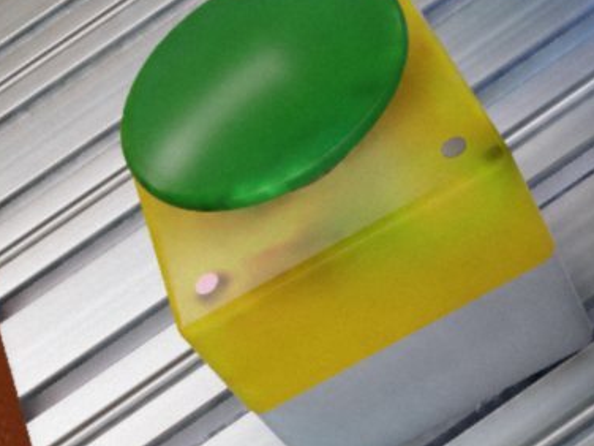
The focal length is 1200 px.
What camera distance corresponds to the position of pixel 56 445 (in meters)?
0.314

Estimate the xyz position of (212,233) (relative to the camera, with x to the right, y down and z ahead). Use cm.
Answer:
(-1.7, 0.2, 23.8)

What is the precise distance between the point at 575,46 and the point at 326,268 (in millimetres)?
133

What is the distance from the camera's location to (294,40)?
0.226 metres

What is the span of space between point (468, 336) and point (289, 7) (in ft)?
0.251

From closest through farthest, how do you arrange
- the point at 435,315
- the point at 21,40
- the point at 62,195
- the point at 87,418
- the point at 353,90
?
the point at 353,90
the point at 435,315
the point at 87,418
the point at 62,195
the point at 21,40

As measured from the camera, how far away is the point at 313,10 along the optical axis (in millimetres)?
230

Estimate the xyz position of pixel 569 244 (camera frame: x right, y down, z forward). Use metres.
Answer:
(0.065, 0.005, 0.283)

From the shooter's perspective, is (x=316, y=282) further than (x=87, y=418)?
No

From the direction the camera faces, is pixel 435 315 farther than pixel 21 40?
No

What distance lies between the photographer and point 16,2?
0.455 m

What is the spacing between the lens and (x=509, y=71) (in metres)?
0.334

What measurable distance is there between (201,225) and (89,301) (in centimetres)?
10.9

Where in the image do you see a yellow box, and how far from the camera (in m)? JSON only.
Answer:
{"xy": [338, 179], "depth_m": 0.232}

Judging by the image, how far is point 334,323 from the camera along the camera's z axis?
0.766ft

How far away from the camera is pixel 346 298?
0.230 metres

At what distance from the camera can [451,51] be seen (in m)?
0.340

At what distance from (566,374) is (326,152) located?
3.46 inches
